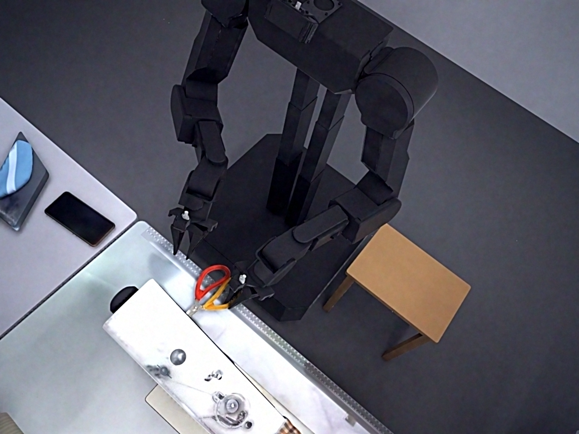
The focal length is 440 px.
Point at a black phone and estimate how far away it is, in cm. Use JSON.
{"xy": [78, 215], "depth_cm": 109.1}
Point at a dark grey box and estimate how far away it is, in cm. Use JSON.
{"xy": [23, 197], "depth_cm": 107.3}
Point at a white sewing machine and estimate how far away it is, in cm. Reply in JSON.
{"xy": [187, 379], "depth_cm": 75.9}
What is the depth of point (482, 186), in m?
2.27
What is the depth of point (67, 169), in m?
1.15
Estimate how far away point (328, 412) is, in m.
0.98
